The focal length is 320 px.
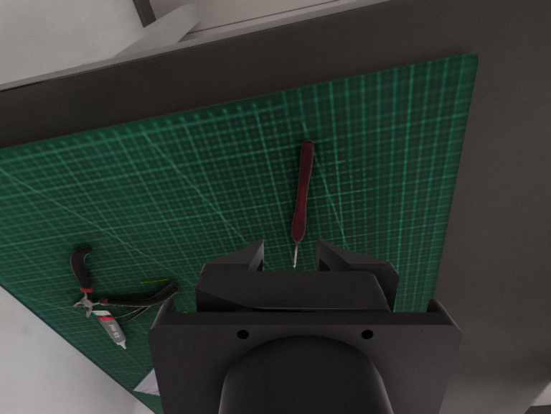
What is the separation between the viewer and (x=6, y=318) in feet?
1.120

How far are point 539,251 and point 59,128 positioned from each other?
43.3cm

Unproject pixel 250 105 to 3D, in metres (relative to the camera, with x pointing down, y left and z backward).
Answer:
(-0.067, 0.017, -0.209)

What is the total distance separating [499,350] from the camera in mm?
432

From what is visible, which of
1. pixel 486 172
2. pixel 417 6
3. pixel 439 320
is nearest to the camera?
pixel 439 320

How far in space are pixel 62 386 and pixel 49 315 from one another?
0.105 m

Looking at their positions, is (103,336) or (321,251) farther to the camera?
(103,336)

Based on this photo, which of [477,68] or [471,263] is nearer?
[477,68]

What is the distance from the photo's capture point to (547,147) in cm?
23.7

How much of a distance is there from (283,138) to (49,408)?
1.395ft

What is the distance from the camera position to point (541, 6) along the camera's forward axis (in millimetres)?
181

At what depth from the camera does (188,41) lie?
0.692 ft

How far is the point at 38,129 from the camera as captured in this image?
0.746 feet

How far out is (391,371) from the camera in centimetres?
10.9

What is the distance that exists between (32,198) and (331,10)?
267 mm

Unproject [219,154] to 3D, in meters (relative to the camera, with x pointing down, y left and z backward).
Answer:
(-0.038, 0.042, -0.233)

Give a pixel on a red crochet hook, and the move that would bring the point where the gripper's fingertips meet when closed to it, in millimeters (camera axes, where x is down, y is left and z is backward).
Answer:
(297,236), offset (-1, -9, -68)

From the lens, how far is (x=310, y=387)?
85mm

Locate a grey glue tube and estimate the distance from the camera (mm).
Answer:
(116, 331), 374 mm
